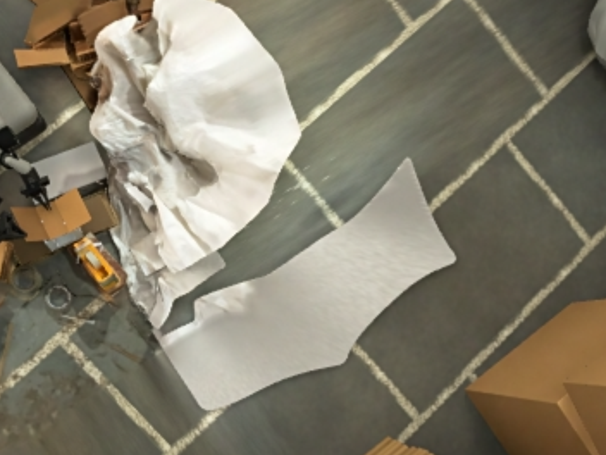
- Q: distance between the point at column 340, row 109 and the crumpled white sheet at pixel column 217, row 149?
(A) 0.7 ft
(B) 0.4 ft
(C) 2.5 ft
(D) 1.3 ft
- C
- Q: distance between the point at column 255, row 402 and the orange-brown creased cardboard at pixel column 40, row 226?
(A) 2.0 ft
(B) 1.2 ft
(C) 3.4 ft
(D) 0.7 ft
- C
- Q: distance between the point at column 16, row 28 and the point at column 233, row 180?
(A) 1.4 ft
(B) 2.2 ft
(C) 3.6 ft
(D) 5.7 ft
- C
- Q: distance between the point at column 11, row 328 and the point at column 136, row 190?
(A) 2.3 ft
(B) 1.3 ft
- A
